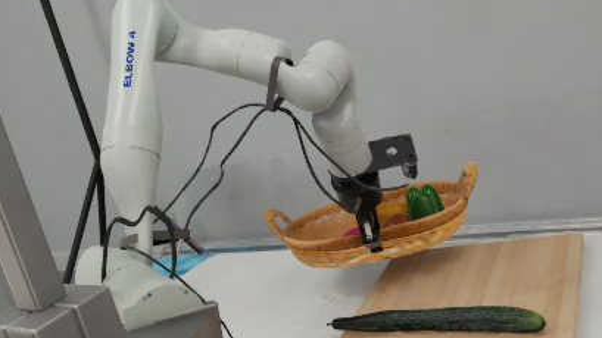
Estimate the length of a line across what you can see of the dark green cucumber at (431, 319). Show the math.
True size ≈ 32.9 cm
Endpoints: (334, 319), (544, 319)
Size in the image = 544 - 334 = 210 px
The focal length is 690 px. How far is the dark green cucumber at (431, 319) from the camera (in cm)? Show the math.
Distance = focal length * true size / size in the image = 690 * 32.9 / 210 = 108.1 cm
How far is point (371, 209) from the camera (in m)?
1.14
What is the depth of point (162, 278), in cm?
78.6
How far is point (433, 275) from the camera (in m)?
1.29
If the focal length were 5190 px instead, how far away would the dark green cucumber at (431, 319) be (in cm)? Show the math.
Distance = focal length * true size / size in the image = 5190 * 32.9 / 210 = 813.1 cm
